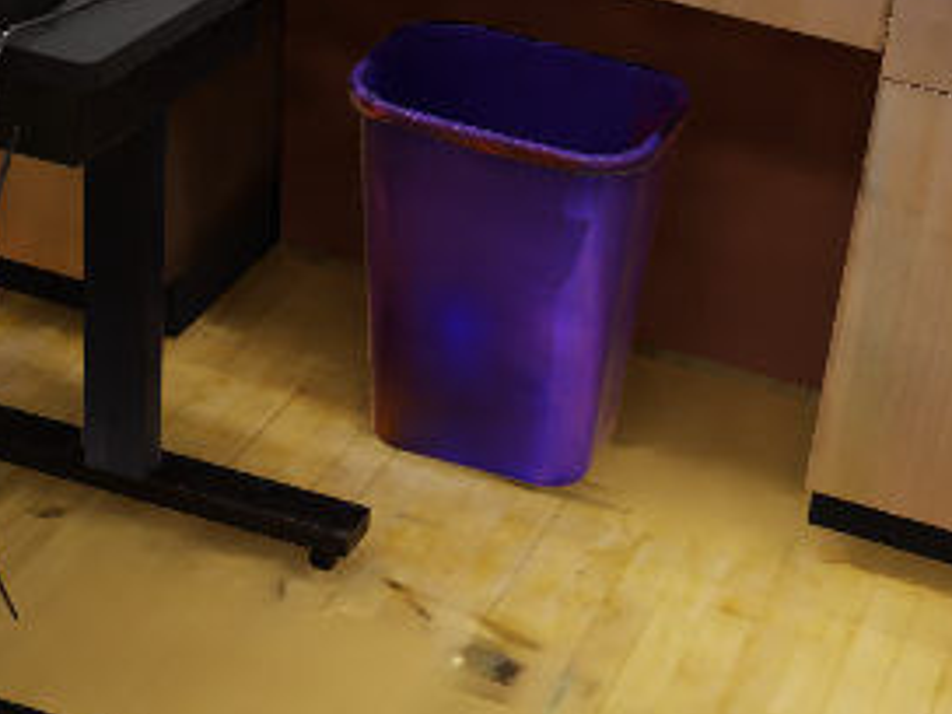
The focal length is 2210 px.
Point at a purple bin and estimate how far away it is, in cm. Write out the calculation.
Location: (484, 344)
Endpoints: (433, 458), (532, 39)
Size in the image = √((532 - 433)² + (458 - 39)²) = 431 px
Actual size ≈ 55.1 cm
Depth = focal length · actual size / size in the image = 2210 · 55.1 / 431 = 282.5 cm
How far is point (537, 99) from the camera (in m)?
2.816
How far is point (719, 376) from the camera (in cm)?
311.5
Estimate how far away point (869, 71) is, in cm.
285.2
